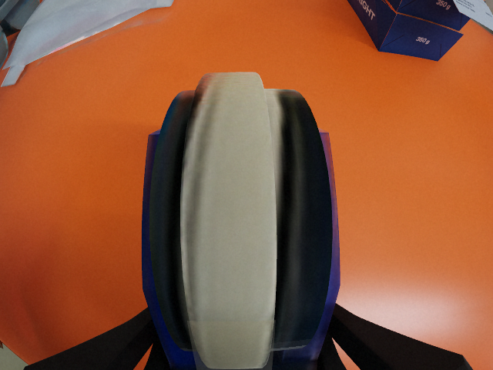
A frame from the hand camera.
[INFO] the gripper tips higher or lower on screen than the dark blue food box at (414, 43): Lower
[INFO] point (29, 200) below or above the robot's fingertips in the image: Above
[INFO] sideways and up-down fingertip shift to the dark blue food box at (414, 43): Right 20.2 cm, up 18.1 cm
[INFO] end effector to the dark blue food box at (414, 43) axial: 14.5 cm
